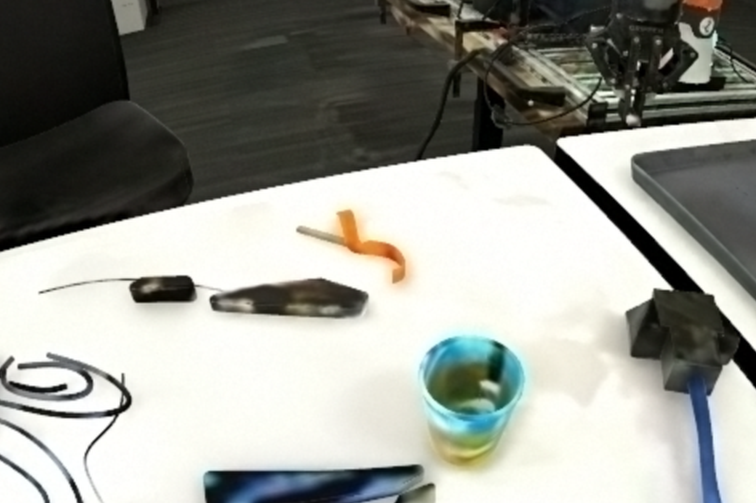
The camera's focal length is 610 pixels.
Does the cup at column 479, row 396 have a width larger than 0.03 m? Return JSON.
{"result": true}
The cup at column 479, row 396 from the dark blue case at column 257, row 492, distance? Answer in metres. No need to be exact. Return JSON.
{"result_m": 0.18}
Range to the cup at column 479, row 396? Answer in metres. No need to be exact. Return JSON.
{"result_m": 0.46}
